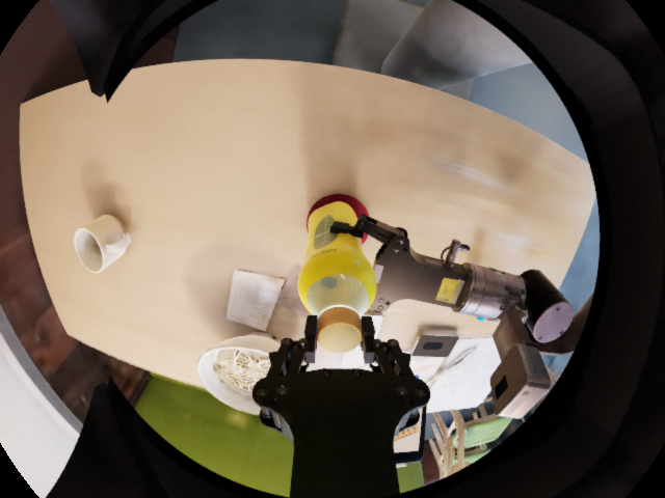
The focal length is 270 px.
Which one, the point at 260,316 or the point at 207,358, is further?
the point at 260,316

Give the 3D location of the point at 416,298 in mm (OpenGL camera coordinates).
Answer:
(88, -52, -267)

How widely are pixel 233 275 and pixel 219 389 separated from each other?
232 mm

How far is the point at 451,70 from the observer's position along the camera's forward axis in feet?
1.16

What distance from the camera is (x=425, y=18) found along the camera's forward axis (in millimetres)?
293

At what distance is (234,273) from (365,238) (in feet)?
0.71

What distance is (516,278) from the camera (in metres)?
0.24

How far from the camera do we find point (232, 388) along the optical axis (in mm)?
445

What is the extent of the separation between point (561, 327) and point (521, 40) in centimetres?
34.1

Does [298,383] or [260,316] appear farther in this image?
[260,316]

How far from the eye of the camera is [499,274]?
246mm

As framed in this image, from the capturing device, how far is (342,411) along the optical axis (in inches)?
4.24

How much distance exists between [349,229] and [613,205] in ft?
0.82

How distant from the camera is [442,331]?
1.517 ft

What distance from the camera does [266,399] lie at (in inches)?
4.38

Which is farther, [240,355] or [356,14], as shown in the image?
[356,14]

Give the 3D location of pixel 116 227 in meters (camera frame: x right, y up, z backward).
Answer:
(-0.375, 0.037, -0.354)

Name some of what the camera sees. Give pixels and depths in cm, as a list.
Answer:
- yellow drink bottle (347, 273): 20.0 cm
- white paper slip (243, 305): 44.1 cm
- mug (109, 234): 33.3 cm
- small dark box (425, 340): 45.5 cm
- black stand (409, 457): 48.1 cm
